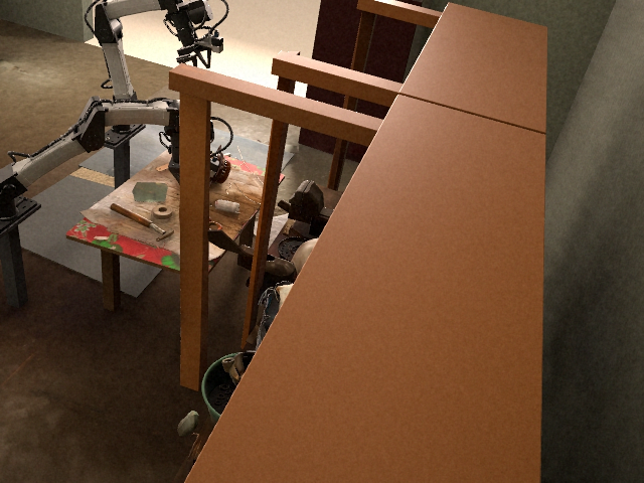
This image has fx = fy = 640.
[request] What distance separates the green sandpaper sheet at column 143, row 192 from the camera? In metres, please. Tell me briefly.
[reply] 2.05 m from the camera.
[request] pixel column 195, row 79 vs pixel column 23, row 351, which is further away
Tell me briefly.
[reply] Farther: pixel column 23, row 351
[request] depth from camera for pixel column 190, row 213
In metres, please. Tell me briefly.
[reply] About 1.55 m from the camera.
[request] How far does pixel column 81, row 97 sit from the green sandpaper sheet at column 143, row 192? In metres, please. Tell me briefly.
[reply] It comes to 1.44 m.
